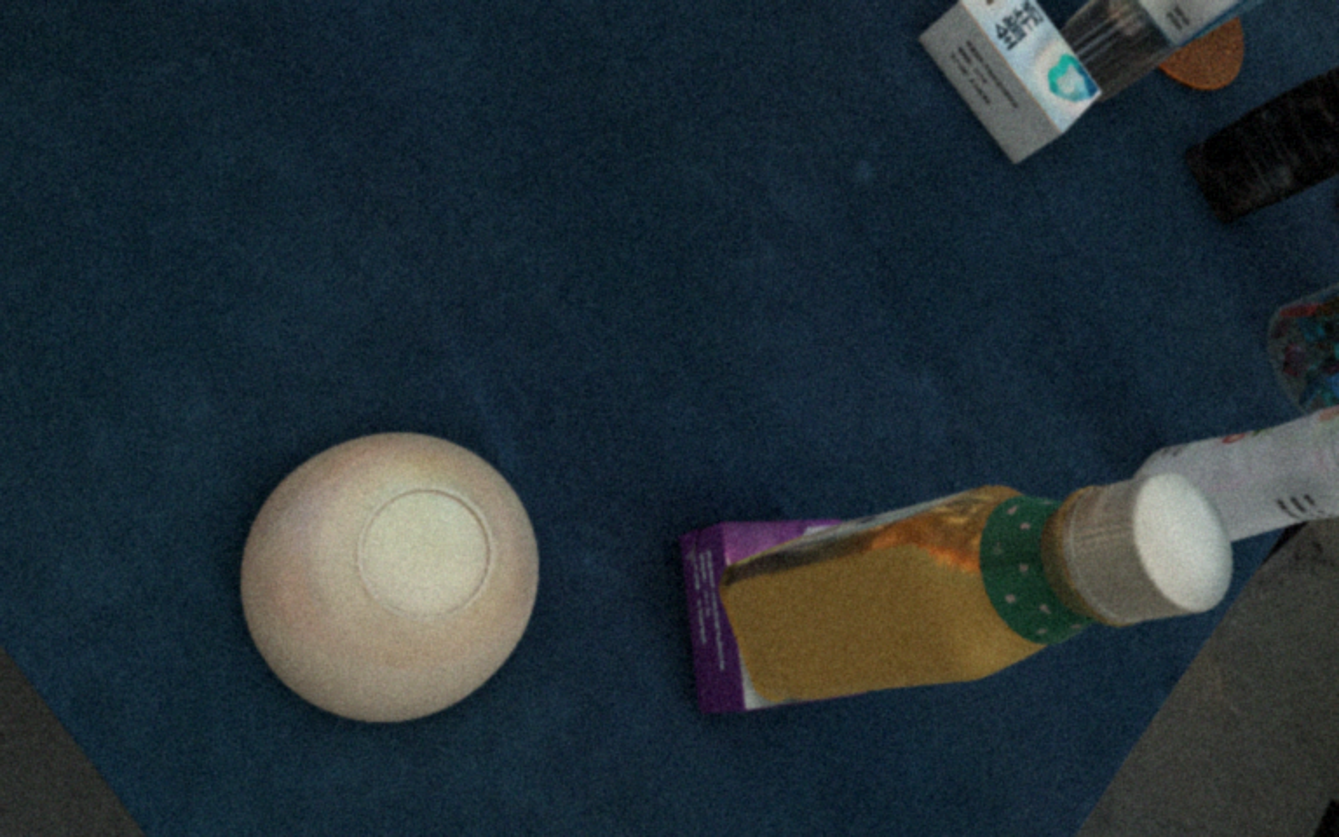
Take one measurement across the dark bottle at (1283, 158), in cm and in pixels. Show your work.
Physical size ≈ 6.6 cm
Opposite edges: (1258, 106), (1300, 191)
Size in the image = √((1300 − 1258)² + (191 − 106)²) = 95 px
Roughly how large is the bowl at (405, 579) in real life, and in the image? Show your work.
Physical size ≈ 10.9 cm
Opposite edges: (256, 644), (524, 510)
Size in the image = √((524 − 256)² + (644 − 510)²) = 300 px
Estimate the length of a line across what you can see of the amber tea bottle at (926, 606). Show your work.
Physical size ≈ 6.1 cm
Opposite edges: (901, 509), (946, 683)
Size in the image = √((946 − 901)² + (683 − 509)²) = 180 px
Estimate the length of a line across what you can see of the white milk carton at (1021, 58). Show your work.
Physical size ≈ 7.4 cm
Opposite edges: (966, 101), (1058, 31)
Size in the image = √((1058 − 966)² + (101 − 31)²) = 116 px
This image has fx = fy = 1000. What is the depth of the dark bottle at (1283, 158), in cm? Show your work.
Depth = focal length × physical size / size in the image = 1000 × 6.6 / 95 = 69.5 cm
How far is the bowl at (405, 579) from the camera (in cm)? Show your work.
Depth = focal length × physical size / size in the image = 1000 × 10.9 / 300 = 36.3 cm
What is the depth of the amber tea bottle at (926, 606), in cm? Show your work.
Depth = focal length × physical size / size in the image = 1000 × 6.1 / 180 = 33.9 cm
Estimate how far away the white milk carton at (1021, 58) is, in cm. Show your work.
Depth = focal length × physical size / size in the image = 1000 × 7.4 / 116 = 63.8 cm
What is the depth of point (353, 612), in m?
0.348
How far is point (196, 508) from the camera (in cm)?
38.4
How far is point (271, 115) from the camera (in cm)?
44.1
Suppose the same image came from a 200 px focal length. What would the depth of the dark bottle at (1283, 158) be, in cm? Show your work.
Depth = focal length × physical size / size in the image = 200 × 6.6 / 95 = 13.9 cm
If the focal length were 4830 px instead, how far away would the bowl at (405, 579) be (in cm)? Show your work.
Depth = focal length × physical size / size in the image = 4830 × 10.9 / 300 = 175.5 cm
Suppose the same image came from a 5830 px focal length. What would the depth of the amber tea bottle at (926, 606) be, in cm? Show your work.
Depth = focal length × physical size / size in the image = 5830 × 6.1 / 180 = 197.6 cm
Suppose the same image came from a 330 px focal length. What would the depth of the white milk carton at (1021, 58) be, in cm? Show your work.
Depth = focal length × physical size / size in the image = 330 × 7.4 / 116 = 21.1 cm
